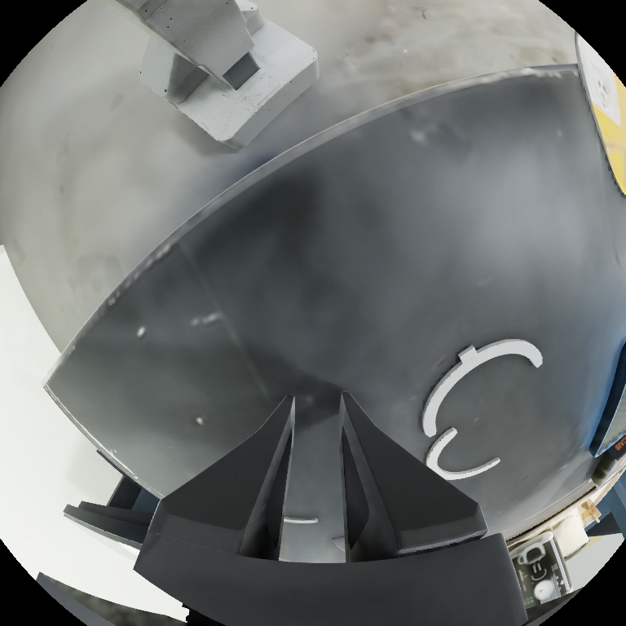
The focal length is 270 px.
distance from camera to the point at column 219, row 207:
8.0 centimetres
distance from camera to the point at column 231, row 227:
8.3 centimetres
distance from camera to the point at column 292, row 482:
14.4 centimetres
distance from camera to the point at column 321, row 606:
2.4 centimetres
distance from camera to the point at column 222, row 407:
11.8 centimetres
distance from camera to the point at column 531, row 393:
10.8 centimetres
